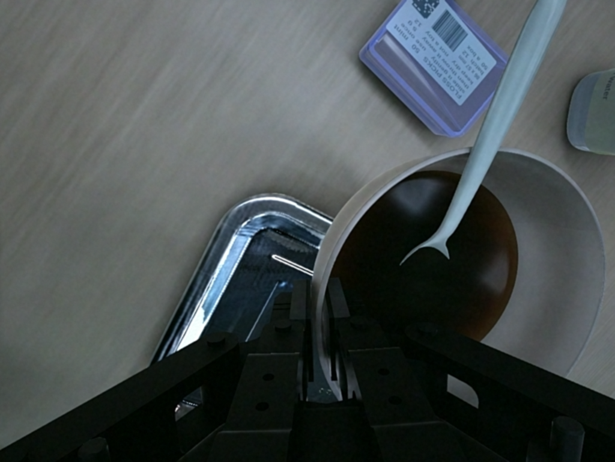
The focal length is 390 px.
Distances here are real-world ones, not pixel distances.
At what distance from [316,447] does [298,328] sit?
0.140 feet

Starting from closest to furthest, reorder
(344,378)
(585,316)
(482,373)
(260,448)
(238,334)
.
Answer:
(260,448) → (482,373) → (344,378) → (585,316) → (238,334)

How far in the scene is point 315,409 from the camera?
81 millimetres

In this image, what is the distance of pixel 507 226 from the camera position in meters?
0.182

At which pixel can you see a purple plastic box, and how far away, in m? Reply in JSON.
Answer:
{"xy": [467, 69], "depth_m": 0.229}

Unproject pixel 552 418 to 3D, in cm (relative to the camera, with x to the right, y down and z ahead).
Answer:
(4.8, 3.7, 7.6)

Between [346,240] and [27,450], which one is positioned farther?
[346,240]

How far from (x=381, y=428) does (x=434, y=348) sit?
0.040 m

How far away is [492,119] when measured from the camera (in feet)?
0.389

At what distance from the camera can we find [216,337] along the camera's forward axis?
0.106 meters

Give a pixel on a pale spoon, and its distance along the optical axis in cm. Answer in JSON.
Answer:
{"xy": [547, 24], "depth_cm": 10.0}

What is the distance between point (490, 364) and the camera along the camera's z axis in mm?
91

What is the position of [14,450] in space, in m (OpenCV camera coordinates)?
(-0.053, 0.039, 0.070)

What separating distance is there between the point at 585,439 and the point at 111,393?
9.6cm

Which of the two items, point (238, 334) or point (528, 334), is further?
point (238, 334)

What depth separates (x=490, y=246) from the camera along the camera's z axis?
0.599 ft

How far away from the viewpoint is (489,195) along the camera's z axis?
176mm

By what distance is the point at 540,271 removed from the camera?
7.07 inches

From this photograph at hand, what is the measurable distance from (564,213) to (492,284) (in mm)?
48
